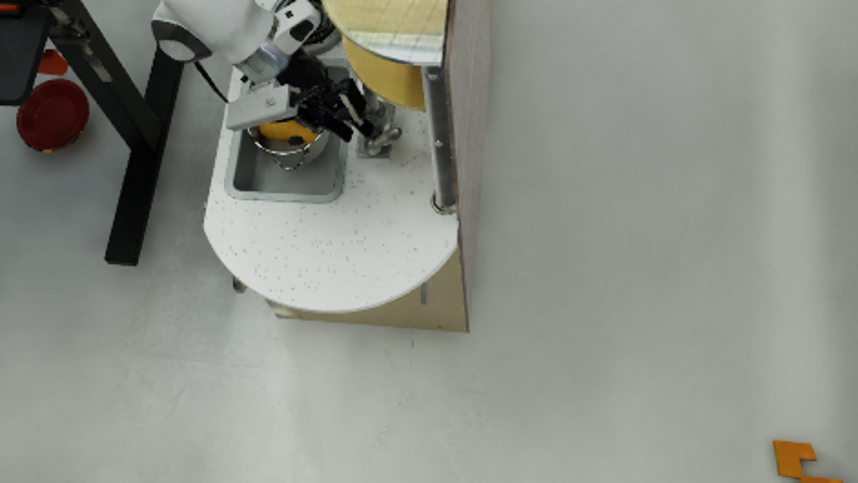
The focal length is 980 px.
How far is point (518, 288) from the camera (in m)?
1.97
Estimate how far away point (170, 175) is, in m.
2.18
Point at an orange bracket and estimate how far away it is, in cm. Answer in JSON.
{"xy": [784, 467], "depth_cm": 176.3}
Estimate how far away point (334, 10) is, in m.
1.09
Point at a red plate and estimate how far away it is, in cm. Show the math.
Pixel: (55, 106)
Endpoints: (30, 145), (75, 84)
Size in the image = sqrt((75 - 30)^2 + (145 - 84)^2) = 76 px
Physical size ≈ 17.4 cm
Distance = focal length * physical size / size in the image = 980 * 17.4 / 76 = 224.4 cm
